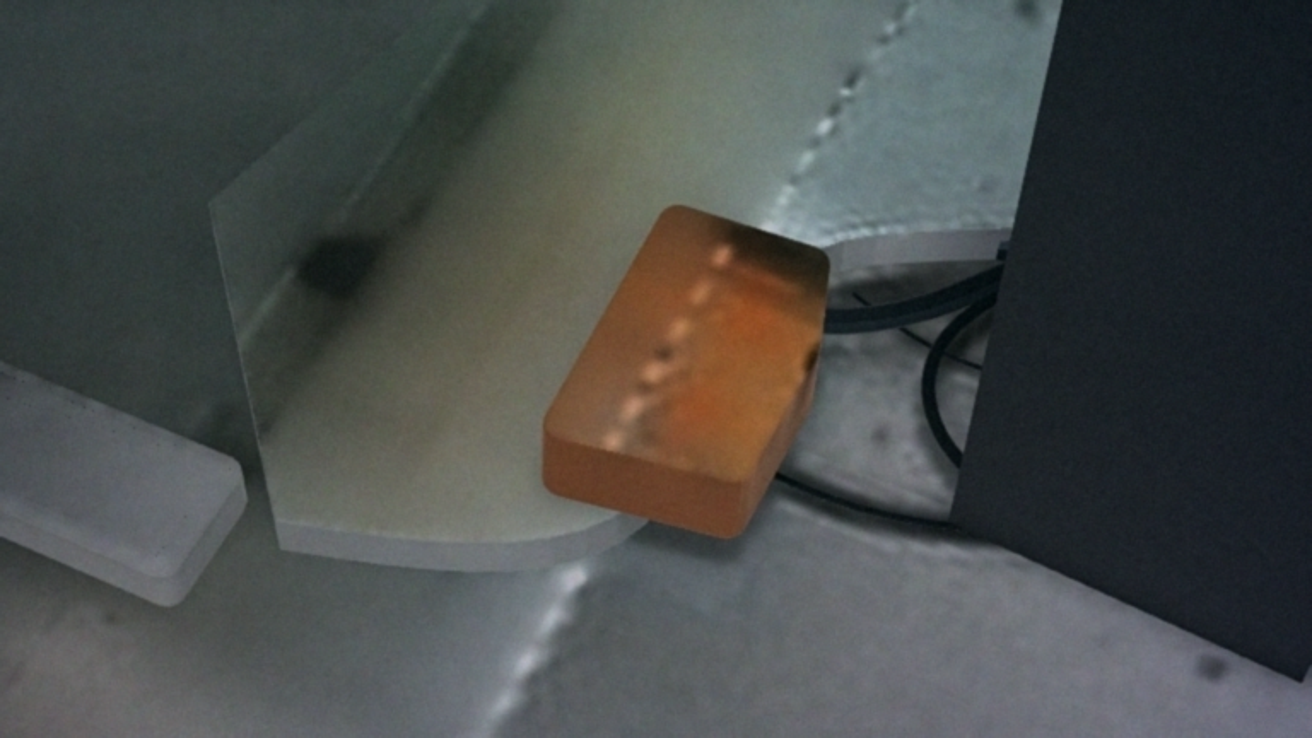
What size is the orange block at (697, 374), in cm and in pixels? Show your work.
Physical span ≈ 12.2 cm
Edge pixels: (622, 512), (775, 234)
Span in pixels = √((775 − 622)² + (512 − 234)²) = 317 px
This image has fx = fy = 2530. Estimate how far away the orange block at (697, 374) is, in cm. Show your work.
Distance from the camera = focal length × physical span / span in pixels = 2530 × 12.2 / 317 = 97.4 cm
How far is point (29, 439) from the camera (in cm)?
92.3
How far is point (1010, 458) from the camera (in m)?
0.898
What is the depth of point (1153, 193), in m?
0.766
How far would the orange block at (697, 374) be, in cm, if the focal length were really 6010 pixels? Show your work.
Distance from the camera = focal length × physical span / span in pixels = 6010 × 12.2 / 317 = 231.3 cm
